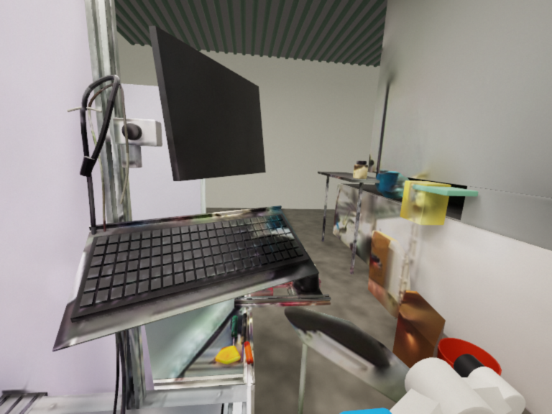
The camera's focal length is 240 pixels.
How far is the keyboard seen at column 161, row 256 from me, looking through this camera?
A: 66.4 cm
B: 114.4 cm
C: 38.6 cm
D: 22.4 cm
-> C: 38.6 cm
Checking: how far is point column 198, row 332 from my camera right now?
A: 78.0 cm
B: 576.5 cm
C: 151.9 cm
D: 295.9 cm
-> A: 78.0 cm
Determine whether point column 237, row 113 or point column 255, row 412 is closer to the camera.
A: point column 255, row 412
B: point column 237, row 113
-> B: point column 237, row 113
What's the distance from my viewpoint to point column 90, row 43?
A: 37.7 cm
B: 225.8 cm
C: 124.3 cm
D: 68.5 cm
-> A: 37.7 cm
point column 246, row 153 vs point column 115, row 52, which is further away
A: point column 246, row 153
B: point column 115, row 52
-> A: point column 246, row 153
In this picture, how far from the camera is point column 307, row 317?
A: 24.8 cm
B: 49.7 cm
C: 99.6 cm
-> C: 99.6 cm
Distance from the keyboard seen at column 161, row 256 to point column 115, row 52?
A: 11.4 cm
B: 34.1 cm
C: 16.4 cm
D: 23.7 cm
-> B: 34.1 cm
